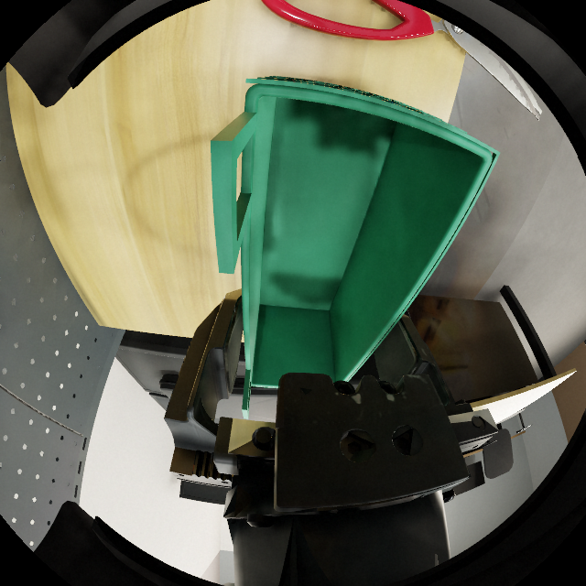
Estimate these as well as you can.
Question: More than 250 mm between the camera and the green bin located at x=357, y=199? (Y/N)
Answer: N

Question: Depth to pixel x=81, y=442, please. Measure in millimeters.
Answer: 179 mm

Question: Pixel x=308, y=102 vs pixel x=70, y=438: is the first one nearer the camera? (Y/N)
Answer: Y

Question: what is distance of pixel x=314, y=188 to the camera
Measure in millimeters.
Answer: 123 mm

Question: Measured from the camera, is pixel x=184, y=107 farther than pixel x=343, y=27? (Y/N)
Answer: Y

